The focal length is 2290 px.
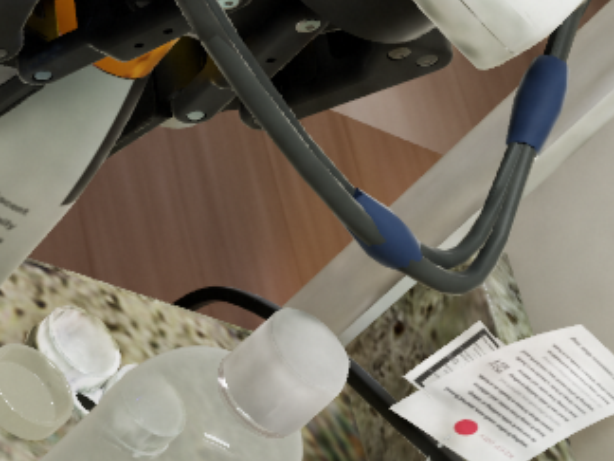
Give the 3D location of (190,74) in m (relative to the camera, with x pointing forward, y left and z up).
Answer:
(0.595, 0.030, 0.040)

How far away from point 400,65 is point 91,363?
26.1cm

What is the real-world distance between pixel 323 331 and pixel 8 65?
121 mm

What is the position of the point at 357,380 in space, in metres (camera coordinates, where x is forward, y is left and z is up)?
(0.811, -0.018, -0.053)

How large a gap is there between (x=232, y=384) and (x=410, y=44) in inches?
4.22

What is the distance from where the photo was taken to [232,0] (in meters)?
0.53

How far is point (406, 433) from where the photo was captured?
2.553ft

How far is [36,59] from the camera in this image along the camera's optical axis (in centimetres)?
55.6

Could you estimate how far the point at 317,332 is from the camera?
2.050ft

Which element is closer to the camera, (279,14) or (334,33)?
(279,14)

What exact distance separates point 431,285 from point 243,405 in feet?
0.47

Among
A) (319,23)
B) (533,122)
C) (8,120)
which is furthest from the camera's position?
(8,120)

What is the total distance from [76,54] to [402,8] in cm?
9.0

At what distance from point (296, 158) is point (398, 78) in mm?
146

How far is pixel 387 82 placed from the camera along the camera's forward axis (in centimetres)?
59.5

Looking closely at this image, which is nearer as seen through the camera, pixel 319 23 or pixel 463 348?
pixel 319 23

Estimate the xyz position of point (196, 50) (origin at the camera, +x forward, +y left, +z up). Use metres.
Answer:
(0.598, 0.029, 0.047)

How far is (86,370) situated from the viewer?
2.597 feet

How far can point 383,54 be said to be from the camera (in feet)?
1.90

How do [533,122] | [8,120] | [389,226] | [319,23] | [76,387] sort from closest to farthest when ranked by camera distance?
[389,226], [533,122], [319,23], [8,120], [76,387]

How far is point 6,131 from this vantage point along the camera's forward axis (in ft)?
1.93

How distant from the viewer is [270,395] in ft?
2.01

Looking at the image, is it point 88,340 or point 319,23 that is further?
point 88,340
